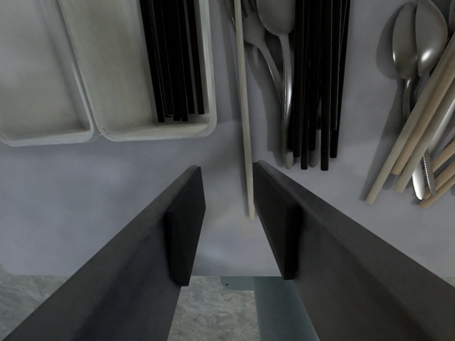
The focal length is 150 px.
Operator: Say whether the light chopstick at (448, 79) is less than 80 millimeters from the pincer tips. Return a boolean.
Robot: false
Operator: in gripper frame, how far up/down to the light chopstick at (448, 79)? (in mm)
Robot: up: 74
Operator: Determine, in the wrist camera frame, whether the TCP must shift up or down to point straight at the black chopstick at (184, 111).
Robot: up
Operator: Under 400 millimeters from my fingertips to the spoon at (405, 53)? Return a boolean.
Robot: true
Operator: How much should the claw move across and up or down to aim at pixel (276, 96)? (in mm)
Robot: right: 52 / up: 66
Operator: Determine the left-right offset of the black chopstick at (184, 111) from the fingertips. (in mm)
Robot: left: 42
